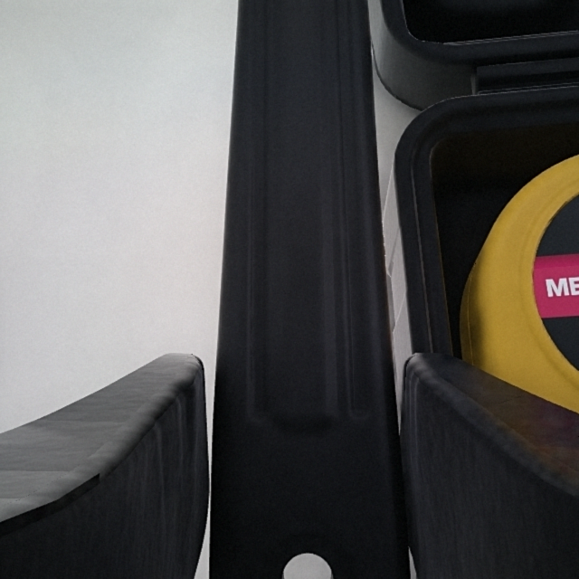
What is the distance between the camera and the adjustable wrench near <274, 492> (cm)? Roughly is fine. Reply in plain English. The estimated depth of the adjustable wrench near <274, 492> from the camera is 9 cm.
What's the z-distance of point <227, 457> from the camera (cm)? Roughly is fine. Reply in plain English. The z-distance from the camera to point <227, 457> is 9 cm.
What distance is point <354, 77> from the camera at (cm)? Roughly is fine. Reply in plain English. The camera sees point <354, 77> at a depth of 10 cm.
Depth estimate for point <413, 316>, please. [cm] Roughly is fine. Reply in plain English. Along the camera's viewing axis, point <413, 316> is 12 cm out.
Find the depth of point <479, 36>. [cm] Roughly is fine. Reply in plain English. Looking through the camera, point <479, 36> is about 17 cm away.
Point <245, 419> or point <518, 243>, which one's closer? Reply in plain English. Looking at point <518, 243> and point <245, 419>, the camera sits closer to point <245, 419>.
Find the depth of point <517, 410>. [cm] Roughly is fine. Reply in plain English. Point <517, 410> is at a depth of 6 cm.
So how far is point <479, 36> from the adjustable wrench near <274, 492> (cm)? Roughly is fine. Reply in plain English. The Euclidean distance from point <479, 36> to the adjustable wrench near <274, 492> measures 13 cm.
